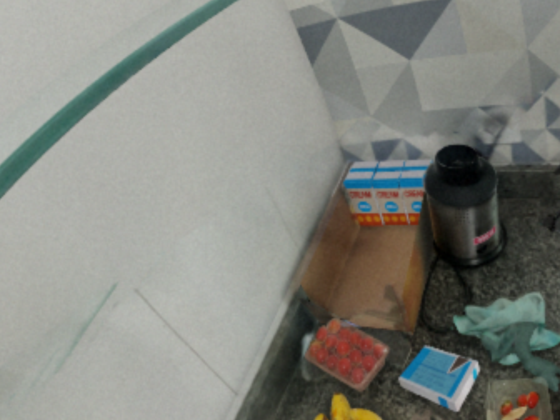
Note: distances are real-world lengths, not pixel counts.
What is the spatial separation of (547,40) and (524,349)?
1.758ft

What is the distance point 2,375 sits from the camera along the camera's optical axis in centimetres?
32.0

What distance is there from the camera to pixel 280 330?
2.289 feet

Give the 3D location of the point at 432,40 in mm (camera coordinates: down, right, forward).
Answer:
(-322, 283, 715)

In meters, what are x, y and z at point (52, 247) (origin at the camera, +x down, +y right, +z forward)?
(0.034, -0.230, 0.383)

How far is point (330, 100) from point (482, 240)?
43.4 centimetres

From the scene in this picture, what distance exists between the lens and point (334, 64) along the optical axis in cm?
83.5

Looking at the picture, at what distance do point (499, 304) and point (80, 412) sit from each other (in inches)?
25.38

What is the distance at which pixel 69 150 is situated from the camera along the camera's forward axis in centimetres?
40.3

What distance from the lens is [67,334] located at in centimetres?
38.9

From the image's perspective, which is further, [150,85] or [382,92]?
[382,92]

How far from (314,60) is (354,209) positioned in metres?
0.341

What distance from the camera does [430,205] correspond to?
746mm

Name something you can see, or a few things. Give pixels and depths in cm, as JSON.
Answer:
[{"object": "cream carton", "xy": [365, 202], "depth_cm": 91.9}, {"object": "brown cardboard box", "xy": [382, 284], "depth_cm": 81.8}]

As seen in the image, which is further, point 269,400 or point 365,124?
point 365,124

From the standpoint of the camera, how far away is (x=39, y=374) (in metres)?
0.354

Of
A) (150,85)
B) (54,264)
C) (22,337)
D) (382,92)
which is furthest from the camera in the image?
(382,92)

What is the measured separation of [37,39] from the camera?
364 mm
